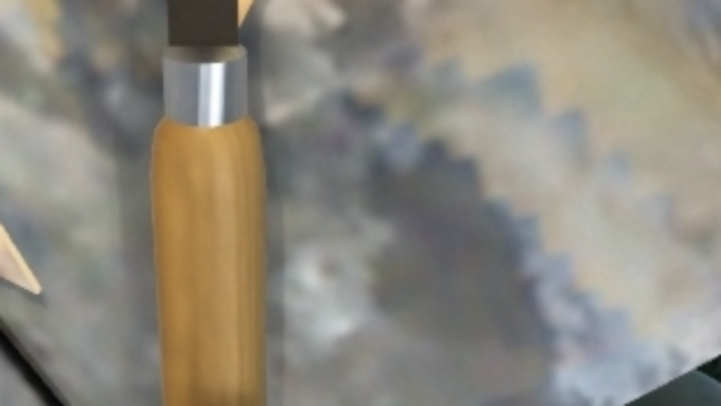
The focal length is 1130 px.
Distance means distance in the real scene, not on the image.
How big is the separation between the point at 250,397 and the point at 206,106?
3.5 centimetres

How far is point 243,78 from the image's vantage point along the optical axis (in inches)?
4.51

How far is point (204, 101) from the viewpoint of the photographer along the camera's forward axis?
0.369 ft

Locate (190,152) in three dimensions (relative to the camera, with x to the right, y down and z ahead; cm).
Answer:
(-1.7, -0.5, 11.3)

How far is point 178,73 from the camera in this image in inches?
4.40

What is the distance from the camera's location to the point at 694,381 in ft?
1.18

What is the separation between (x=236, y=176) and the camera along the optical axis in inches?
4.54

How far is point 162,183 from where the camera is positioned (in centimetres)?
11.6

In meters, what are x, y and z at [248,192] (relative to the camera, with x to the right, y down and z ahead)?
(-0.012, -0.001, 0.117)

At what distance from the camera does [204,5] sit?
0.11 metres

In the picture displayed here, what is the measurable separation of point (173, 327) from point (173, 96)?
26mm

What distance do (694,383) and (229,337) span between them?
266mm

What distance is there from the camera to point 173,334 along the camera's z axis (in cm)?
12.3
